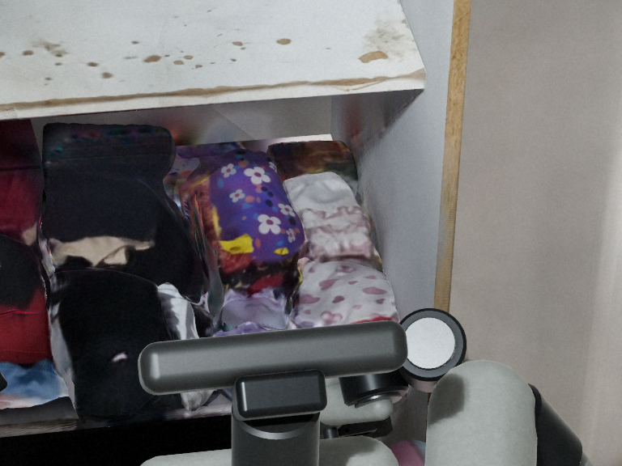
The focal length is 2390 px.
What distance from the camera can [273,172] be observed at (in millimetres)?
2555

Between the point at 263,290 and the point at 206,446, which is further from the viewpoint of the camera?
the point at 206,446

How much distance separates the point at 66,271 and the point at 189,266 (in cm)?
13.2

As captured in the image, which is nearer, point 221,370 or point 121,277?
point 221,370

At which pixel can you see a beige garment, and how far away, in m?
(56, 251), 2.496 m

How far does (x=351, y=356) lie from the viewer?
62.53 inches

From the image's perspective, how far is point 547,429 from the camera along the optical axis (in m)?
1.787

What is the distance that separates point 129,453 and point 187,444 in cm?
6.9

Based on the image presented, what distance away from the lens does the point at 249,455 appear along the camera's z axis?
160.5 cm

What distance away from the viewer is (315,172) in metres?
2.633

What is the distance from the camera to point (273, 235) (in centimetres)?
247.9

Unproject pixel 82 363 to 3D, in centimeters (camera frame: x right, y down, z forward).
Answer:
(-22.9, 13.1, 239.3)

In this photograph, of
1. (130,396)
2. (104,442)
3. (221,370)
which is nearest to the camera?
(221,370)

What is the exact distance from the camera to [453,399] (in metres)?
1.768

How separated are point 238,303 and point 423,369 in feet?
1.667

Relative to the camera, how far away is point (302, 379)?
1574mm

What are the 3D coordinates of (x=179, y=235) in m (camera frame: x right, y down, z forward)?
(-0.140, 0.002, 2.544)

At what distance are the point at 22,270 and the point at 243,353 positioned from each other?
0.878 metres
